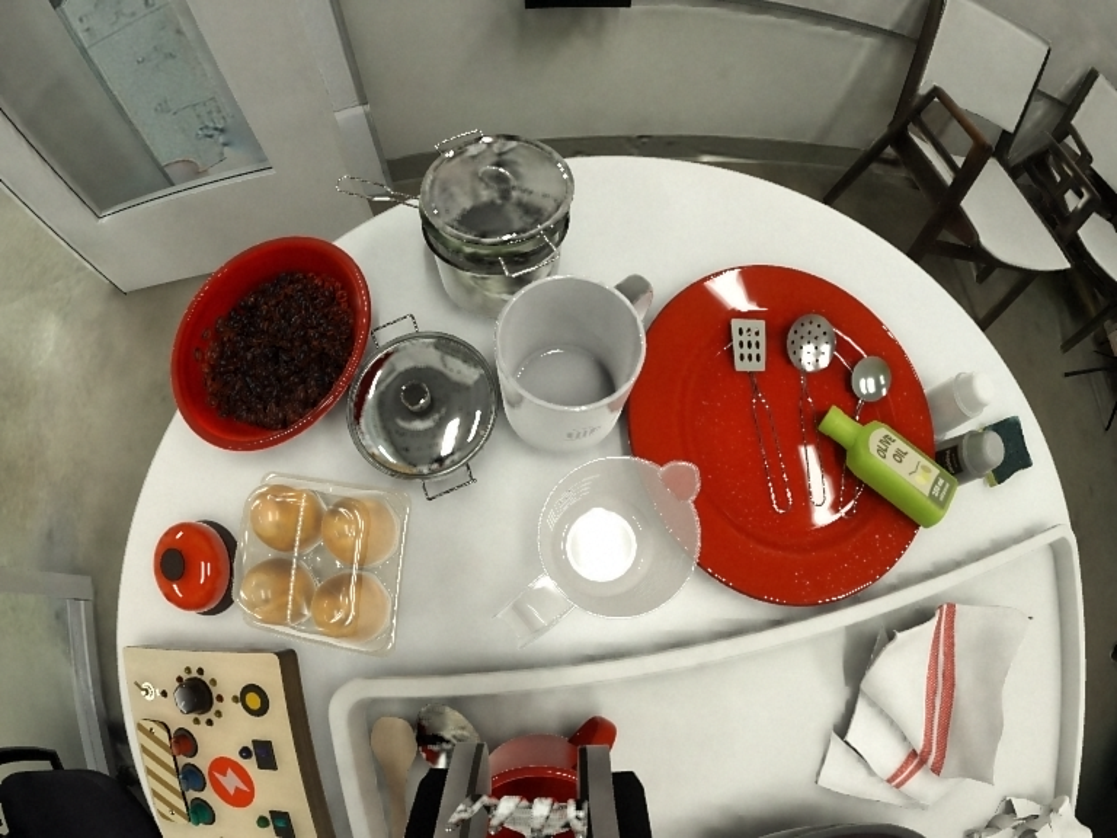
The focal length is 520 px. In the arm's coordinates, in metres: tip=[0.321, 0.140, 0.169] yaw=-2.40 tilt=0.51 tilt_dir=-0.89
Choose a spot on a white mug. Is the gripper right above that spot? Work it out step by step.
White mug: pixel (588, 361)
Where the gripper would land: (537, 645)
Gap right in the image ≈ 0.033 m
Gap up in the image ≈ 0.193 m
Image right, in the arm's axes = (cos(yaw), sin(yaw)) = (cos(-2.40), sin(-2.40)) = (-0.737, -0.675)
Image up, in the arm's axes = (-sin(yaw), cos(yaw)) = (0.675, -0.737)
Move = gap right × image right + gap up × image up = 0.033 × (-0.737, -0.675) + 0.193 × (0.675, -0.737) = (0.106, -0.165) m
New position = tip + move = (0.321, 0.140) + (0.106, -0.165) = (0.427, -0.025) m
Length of the move = √(0.106² + (-0.165)²) = 0.196 m
Lined up (within 0.02 m)? 0.196 ≥ 0.02, so no
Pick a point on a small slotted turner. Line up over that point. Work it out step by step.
Small slotted turner: pixel (743, 351)
Where the gripper would land: (537, 645)
Gap right in the image ≈ 0.150 m
Gap up in the image ≈ 0.204 m
Image right, in the arm's axes = (cos(yaw), sin(yaw)) = (cos(-2.40), sin(-2.40)) = (-0.737, -0.675)
Image up, in the arm's axes = (-sin(yaw), cos(yaw)) = (0.675, -0.737)
Move = gap right × image right + gap up × image up = 0.150 × (-0.737, -0.675) + 0.204 × (0.675, -0.737) = (0.027, -0.252) m
New position = tip + move = (0.321, 0.140) + (0.027, -0.252) = (0.348, -0.112) m
Length of the move = √(0.027² + (-0.252)²) = 0.253 m
Lined up before the move (within 0.02 m)? 0.253 ≥ 0.02, so no
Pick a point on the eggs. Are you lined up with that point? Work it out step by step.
Eggs: pixel (351, 555)
Where the gripper would land: (537, 645)
Gap right in the image ≈ -0.100 m
Gap up in the image ≈ 0.054 m
Image right, in the arm's axes = (cos(yaw), sin(yaw)) = (cos(-2.40), sin(-2.40)) = (-0.737, -0.675)
Image up, in the arm's axes = (-sin(yaw), cos(yaw)) = (0.675, -0.737)
Move = gap right × image right + gap up × image up = -0.100 × (-0.737, -0.675) + 0.054 × (0.675, -0.737) = (0.110, 0.028) m
New position = tip + move = (0.321, 0.140) + (0.110, 0.028) = (0.431, 0.168) m
Length of the move = √(0.110² + 0.028²) = 0.114 m
Lined up (within 0.02 m)? 0.114 ≥ 0.02, so no
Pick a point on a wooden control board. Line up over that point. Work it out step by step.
Wooden control board: pixel (236, 757)
Where the gripper would land: (537, 645)
Gap right in the image ≈ -0.205 m
Gap up in the image ≈ -0.097 m
Image right, in the arm's axes = (cos(yaw), sin(yaw)) = (cos(-2.40), sin(-2.40)) = (-0.737, -0.675)
Image up, in the arm's axes = (-sin(yaw), cos(yaw)) = (0.675, -0.737)
Move = gap right × image right + gap up × image up = -0.205 × (-0.737, -0.675) + (-0.097) × (0.675, -0.737) = (0.086, 0.210) m
New position = tip + move = (0.321, 0.140) + (0.086, 0.210) = (0.407, 0.350) m
Length of the move = √(0.086² + 0.210²) = 0.227 m
Lined up before the move (within 0.02 m)? 0.227 ≥ 0.02, so no
